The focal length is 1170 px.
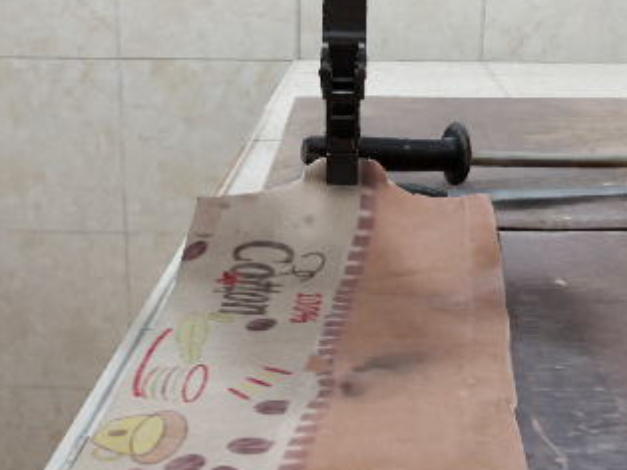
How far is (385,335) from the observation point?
0.546 metres

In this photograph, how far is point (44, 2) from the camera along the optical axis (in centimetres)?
206.8

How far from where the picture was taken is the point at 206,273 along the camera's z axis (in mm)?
612

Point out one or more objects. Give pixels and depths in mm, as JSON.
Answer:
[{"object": "honing steel", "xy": [456, 166], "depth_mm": 892}]

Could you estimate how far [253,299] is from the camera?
1.916ft

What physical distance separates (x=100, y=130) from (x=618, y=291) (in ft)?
5.251

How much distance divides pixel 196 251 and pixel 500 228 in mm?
239

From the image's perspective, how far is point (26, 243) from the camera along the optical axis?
2182 millimetres

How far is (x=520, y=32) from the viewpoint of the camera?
6.696 ft

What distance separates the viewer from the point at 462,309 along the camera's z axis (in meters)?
0.588

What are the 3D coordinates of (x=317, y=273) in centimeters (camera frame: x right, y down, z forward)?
(0.2, 2.1, 61.4)

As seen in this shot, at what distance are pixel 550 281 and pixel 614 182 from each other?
11.51 inches

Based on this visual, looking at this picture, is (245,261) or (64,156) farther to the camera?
(64,156)

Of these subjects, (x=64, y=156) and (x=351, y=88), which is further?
(x=64, y=156)

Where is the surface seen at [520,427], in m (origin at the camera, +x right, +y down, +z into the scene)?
(0.082, 0.076, 0.458)

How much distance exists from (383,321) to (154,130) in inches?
63.03

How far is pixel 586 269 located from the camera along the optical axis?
26.59 inches

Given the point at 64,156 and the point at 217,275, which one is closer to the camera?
the point at 217,275
